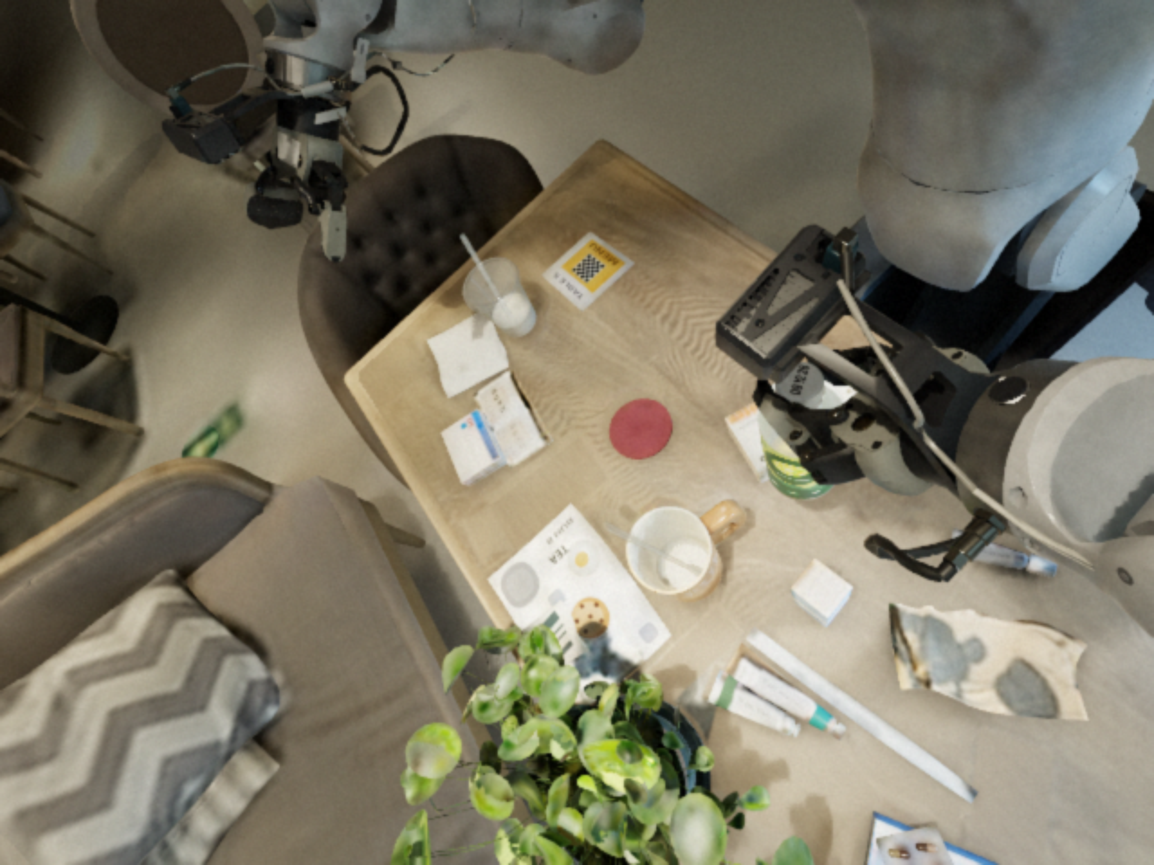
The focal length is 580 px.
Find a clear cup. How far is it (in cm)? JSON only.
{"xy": [518, 323], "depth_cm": 89.3}
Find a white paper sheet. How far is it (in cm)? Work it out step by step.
Location: (480, 343)
Edge pixels: (438, 367), (499, 337)
Size in pixels = √((499 − 438)² + (367 − 337)²) = 68 px
Physical size ≈ 11.6 cm
Distance from the camera = focal length × physical size ÷ size in pixels = 580 × 11.6 ÷ 68 = 98.9 cm
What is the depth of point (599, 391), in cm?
84.3
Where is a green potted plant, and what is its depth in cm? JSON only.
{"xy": [648, 781], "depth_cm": 39.7}
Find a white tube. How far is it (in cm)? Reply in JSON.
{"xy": [738, 696], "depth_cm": 63.4}
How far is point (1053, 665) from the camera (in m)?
0.539
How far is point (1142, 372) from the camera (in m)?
0.205
